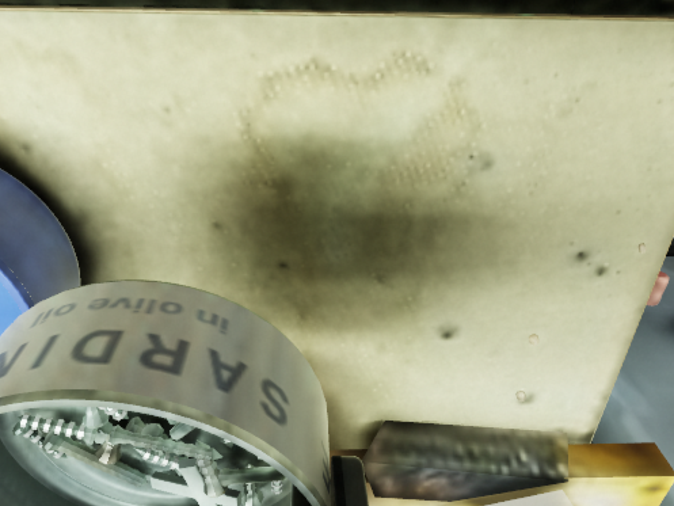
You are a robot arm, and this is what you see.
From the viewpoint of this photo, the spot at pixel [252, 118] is 6.8 inches away.
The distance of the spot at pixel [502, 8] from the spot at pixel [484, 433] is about 7.0 inches.
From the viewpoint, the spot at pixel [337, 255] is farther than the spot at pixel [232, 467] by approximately 2.7 inches.
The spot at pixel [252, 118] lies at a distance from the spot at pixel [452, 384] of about 5.7 inches.
